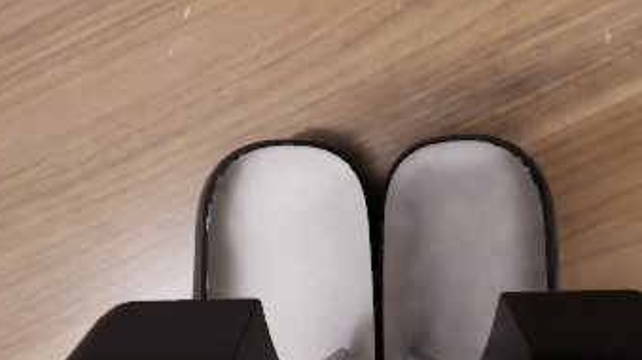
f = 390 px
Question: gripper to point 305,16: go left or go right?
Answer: left

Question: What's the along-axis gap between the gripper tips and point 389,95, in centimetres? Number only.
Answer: 5.7

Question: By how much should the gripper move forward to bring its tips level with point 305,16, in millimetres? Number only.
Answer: 75

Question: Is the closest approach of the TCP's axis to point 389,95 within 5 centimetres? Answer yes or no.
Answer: No.

